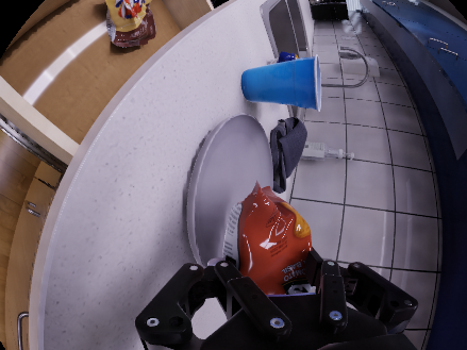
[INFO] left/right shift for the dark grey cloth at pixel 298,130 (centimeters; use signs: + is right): 12.6
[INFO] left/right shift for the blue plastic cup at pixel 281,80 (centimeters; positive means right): 3.6
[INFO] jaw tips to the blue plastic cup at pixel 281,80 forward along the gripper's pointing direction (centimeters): 10.8
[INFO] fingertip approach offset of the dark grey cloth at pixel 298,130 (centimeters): 31.7
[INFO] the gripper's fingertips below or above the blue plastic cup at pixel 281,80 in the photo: below
